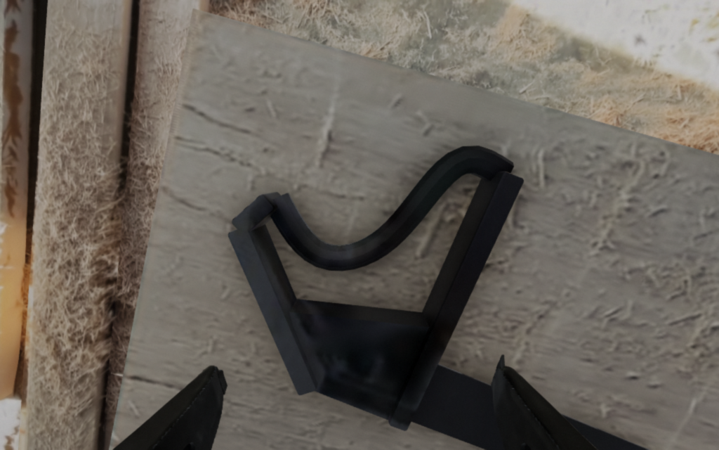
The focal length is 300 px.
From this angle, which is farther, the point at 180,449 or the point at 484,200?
the point at 484,200

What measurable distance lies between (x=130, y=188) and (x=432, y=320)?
945 millimetres

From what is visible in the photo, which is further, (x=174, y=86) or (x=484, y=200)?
(x=174, y=86)

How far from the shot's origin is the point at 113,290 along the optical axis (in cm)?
86.1

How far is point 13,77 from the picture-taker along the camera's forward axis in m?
0.745

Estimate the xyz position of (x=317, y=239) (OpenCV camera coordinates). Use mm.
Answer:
(-15, 5, 111)

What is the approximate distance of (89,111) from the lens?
0.709 metres

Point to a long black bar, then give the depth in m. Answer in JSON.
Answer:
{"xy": [404, 377], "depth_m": 0.114}

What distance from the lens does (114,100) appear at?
0.726 meters

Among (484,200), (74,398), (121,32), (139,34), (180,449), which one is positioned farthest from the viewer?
(74,398)

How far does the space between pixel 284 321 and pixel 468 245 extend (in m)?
0.071

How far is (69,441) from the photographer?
0.846 meters

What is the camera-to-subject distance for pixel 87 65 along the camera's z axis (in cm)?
69.3

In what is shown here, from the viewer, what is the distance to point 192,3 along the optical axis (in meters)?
0.730

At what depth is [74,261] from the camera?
765mm

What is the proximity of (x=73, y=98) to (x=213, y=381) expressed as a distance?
945mm

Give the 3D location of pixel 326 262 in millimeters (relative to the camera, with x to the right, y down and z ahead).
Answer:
(-12, 14, 109)

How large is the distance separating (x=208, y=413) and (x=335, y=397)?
0.152 feet
